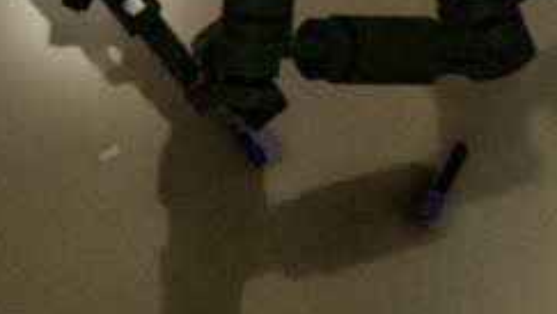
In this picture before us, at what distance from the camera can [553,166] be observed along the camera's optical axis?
461.4 cm

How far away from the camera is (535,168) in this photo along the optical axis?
4612 millimetres

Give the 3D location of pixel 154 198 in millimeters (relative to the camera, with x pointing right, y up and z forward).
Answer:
(-120, -40, 4568)

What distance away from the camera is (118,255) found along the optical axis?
4.557 meters

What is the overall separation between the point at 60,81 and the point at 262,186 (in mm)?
221

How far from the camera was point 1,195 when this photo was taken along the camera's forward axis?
4552 millimetres

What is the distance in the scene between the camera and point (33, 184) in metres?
4.557

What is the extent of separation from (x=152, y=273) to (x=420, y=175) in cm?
28.0

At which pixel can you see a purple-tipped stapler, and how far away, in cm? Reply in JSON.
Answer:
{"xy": [429, 216], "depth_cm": 455.2}

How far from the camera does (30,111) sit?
179.74 inches

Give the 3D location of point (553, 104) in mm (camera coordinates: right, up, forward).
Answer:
(270, 52, 4622)

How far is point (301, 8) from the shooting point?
181.36 inches

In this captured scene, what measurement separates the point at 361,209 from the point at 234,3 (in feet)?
1.728

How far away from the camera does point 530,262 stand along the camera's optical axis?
4.600 meters

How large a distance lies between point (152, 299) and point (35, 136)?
0.194m
